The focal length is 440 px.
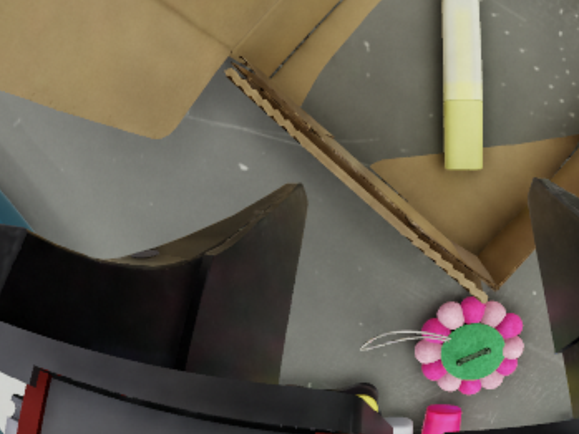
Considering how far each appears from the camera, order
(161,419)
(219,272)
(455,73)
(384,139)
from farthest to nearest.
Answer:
(384,139) → (455,73) → (219,272) → (161,419)

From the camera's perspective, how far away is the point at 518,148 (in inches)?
9.77

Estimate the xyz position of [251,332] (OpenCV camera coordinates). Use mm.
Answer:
(-10, 29, 109)

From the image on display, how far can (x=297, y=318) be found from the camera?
302 millimetres

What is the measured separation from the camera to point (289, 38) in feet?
0.839

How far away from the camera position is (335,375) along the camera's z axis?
0.302 metres

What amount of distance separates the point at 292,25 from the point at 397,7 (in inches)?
2.79

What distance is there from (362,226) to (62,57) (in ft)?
0.656

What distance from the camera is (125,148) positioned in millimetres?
317

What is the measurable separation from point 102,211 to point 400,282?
228 mm

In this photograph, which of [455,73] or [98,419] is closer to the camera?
[98,419]

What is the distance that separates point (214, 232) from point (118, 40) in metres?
0.105

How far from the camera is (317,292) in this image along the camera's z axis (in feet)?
0.969

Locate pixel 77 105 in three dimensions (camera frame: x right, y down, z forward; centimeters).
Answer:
(-9.0, -4.1, 16.7)

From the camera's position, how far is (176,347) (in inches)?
3.13

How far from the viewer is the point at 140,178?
1.040ft

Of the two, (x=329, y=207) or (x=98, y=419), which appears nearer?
(x=98, y=419)
